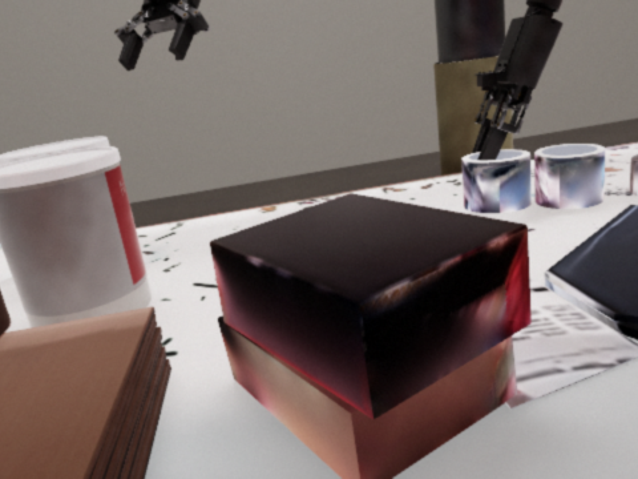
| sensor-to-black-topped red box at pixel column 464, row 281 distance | 332 millimeters |
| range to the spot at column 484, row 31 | 1069 millimeters |
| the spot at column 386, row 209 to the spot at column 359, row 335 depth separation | 150 millimeters |
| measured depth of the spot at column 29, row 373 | 403 millimeters |
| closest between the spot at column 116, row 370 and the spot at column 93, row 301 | the spot at column 116, row 370 |
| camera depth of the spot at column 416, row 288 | 308 millimeters |
